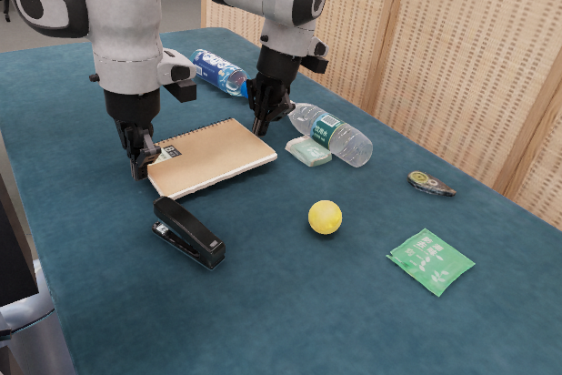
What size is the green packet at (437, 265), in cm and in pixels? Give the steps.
True size: about 8.7 cm
Endpoints: (406, 240), (455, 279)
Size in pixels = sqrt((455 - 406)^2 + (279 - 240)^2) = 63 px
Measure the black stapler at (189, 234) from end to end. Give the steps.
True size: about 12.0 cm
Endpoints: (152, 209), (224, 257)
Size in pixels = sqrt((224 - 152)^2 + (257 - 209)^2) = 87 px
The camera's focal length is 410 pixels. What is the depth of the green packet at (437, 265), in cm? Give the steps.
Depth = focal length * true size / size in pixels = 410 * 8.7 / 63 = 56.6 cm
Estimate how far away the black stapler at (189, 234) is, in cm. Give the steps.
Depth = focal length * true size / size in pixels = 410 * 12.0 / 87 = 56.6 cm
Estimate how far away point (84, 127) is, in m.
0.81
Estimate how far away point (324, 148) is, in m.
0.79
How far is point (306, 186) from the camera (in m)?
0.72
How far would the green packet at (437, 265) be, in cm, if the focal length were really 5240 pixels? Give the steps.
Depth = focal length * true size / size in pixels = 5240 * 8.7 / 63 = 723.6 cm
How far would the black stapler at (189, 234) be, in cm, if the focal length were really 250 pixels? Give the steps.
Depth = focal length * true size / size in pixels = 250 * 12.0 / 87 = 34.5 cm
